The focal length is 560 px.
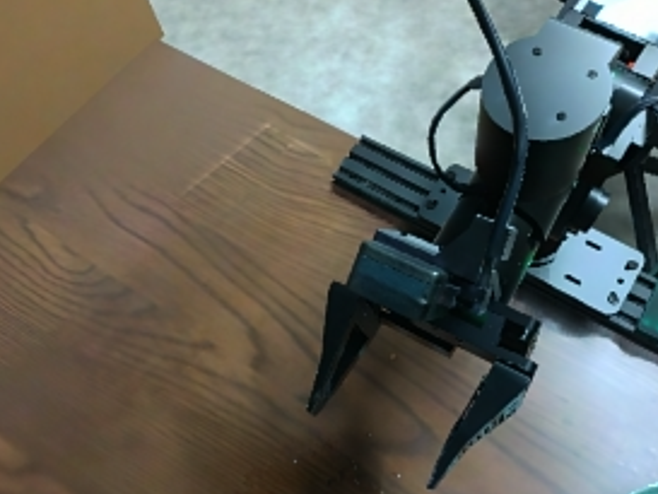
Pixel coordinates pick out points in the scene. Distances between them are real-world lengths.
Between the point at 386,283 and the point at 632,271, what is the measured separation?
343mm

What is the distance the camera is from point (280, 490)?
0.467m

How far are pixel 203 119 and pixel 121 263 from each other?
19.5cm

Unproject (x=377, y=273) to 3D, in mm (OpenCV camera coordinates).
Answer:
(21, 13, 247)

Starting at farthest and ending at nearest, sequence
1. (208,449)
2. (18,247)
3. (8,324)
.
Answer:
(18,247) → (8,324) → (208,449)

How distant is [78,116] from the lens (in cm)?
70.3

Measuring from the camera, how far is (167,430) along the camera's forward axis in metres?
0.506

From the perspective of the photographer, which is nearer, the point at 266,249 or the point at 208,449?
the point at 208,449

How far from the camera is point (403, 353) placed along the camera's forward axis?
0.513m

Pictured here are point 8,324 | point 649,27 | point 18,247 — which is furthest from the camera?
point 18,247

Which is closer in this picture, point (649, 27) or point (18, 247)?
point (649, 27)

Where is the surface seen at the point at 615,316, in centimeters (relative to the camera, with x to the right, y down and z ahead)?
(25.5, 6.3, 48.5)

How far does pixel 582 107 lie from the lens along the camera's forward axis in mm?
252

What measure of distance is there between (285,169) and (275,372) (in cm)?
22.7

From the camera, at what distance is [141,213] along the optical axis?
62.5cm

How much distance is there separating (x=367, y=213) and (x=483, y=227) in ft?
1.163

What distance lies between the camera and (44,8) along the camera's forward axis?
0.619 m

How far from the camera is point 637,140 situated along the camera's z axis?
0.329 meters

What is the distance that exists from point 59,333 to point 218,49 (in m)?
1.404

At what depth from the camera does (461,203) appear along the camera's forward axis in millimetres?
333

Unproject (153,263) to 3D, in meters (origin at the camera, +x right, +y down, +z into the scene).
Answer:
(-0.181, 0.020, 0.593)

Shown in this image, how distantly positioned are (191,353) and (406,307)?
1.153 ft
